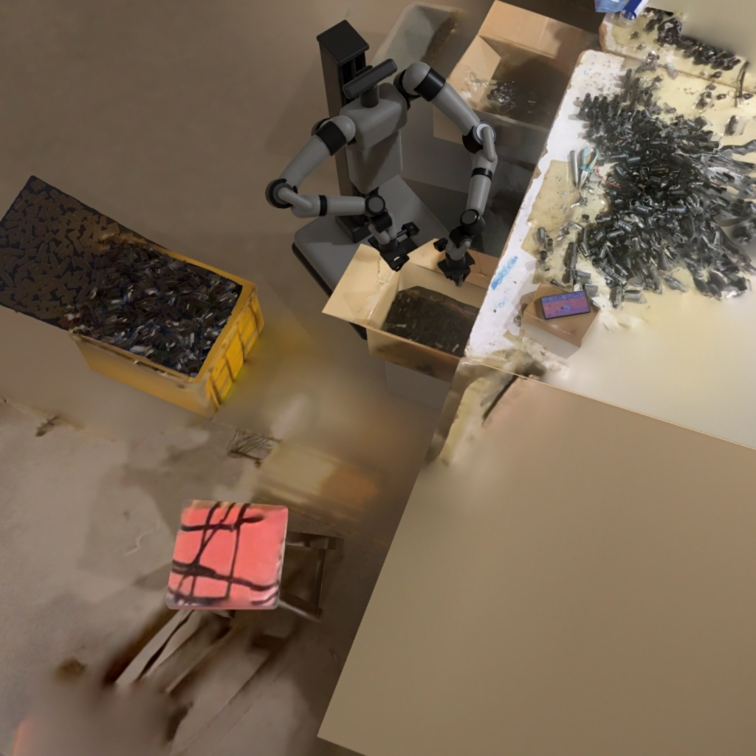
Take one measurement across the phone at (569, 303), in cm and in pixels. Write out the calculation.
Actual size ≈ 14.3 cm
Opposite edges: (541, 308), (589, 301)
Size in pixels = √((589 − 541)² + (308 − 301)²) = 49 px
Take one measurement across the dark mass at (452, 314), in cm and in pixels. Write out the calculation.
Actual size ≈ 12.3 cm
Opposite edges: (450, 297), (454, 331)
Size in pixels = √((454 − 450)² + (331 − 297)²) = 34 px
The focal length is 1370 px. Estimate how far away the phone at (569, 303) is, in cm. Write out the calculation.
Depth = focal length × actual size ÷ size in pixels = 1370 × 14.3 ÷ 49 = 399.8 cm
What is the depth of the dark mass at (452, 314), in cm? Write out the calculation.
Depth = focal length × actual size ÷ size in pixels = 1370 × 12.3 ÷ 34 = 495.6 cm
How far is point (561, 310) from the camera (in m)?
4.088
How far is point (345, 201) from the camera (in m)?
4.109
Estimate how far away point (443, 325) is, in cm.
462.6
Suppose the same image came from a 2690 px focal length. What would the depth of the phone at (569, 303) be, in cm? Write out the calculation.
Depth = focal length × actual size ÷ size in pixels = 2690 × 14.3 ÷ 49 = 785.0 cm
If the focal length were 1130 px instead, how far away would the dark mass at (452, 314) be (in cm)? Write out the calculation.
Depth = focal length × actual size ÷ size in pixels = 1130 × 12.3 ÷ 34 = 408.8 cm
